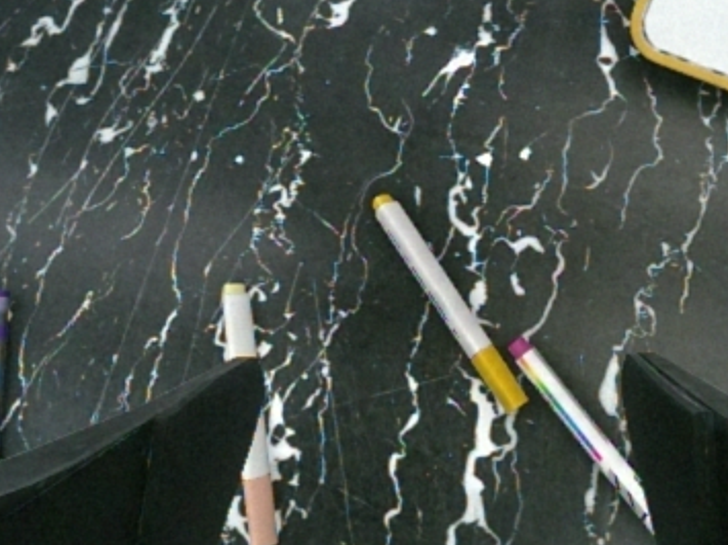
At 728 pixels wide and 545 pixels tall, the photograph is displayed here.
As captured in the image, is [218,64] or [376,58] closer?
[376,58]

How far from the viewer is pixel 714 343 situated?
0.24m

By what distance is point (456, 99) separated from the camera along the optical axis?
0.31 meters

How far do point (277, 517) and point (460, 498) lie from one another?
0.09 meters

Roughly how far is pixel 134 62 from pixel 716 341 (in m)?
0.35

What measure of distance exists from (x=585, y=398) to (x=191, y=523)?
18.9cm

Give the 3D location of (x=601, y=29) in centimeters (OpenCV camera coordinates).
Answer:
(12.7, -13.0, 28.7)

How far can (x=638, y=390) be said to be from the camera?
0.12 m

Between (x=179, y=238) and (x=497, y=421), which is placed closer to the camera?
(x=497, y=421)

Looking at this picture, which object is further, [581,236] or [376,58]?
[376,58]

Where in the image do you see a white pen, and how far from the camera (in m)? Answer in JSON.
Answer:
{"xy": [234, 310], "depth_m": 0.313}

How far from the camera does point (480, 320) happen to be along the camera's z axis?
282 millimetres

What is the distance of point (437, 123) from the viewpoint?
308mm

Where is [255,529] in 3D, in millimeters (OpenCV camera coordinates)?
(-43, 113, 288)

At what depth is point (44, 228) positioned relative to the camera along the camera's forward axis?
372mm

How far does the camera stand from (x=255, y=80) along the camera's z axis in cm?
34.9

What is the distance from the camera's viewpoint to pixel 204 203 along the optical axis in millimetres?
343

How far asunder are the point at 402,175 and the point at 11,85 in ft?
0.82
